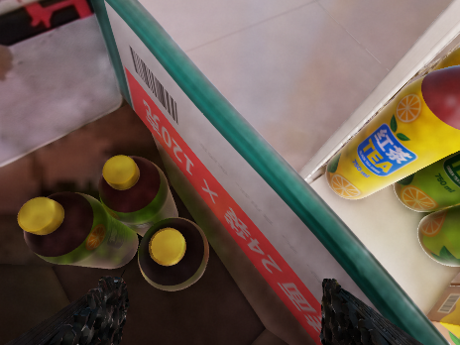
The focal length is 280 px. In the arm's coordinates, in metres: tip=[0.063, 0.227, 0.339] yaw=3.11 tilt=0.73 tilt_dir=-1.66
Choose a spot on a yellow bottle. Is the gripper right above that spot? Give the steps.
Yellow bottle: at (431, 118)
Going straight down, the gripper lands at: (207, 282)
Error right in the image ≈ 0.172 m
Error up in the image ≈ 0.130 m
Image right, in the arm's axes = (cos(yaw), sin(yaw)) = (cos(3.11), sin(3.11)) = (-1.000, 0.032)
Image up, in the arm's axes = (-sin(yaw), cos(yaw)) = (-0.032, -1.000)
Move = error right × image right + error up × image up = 0.172 × (-1.000, 0.032) + 0.130 × (-0.032, -1.000) = (-0.176, -0.124) m
Target = tip + move = (0.063, 0.227) + (-0.176, -0.124) = (-0.113, 0.103) m
Length of the move = √((-0.176)² + (-0.124)²) = 0.215 m
Lined up (within 0.02 m)? 0.215 ≥ 0.02, so no
